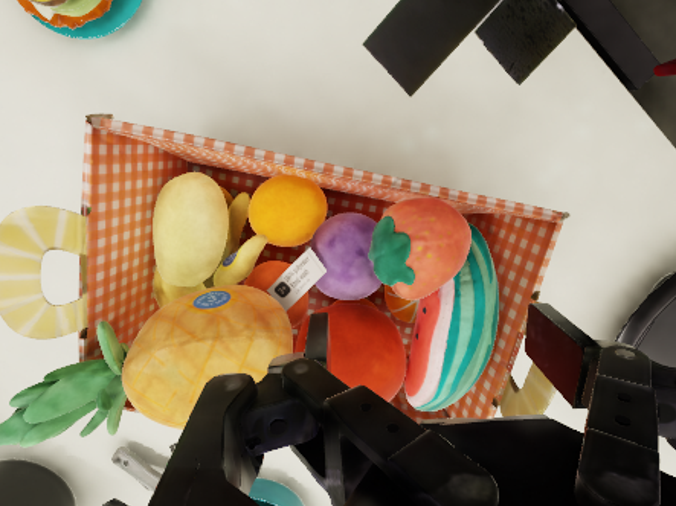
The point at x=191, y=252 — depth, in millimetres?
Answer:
262mm
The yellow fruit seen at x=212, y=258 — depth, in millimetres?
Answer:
272mm
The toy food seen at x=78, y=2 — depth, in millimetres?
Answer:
254mm
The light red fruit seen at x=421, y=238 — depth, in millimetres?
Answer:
209mm
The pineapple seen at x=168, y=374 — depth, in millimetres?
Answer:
216mm
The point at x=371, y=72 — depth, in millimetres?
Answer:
302mm
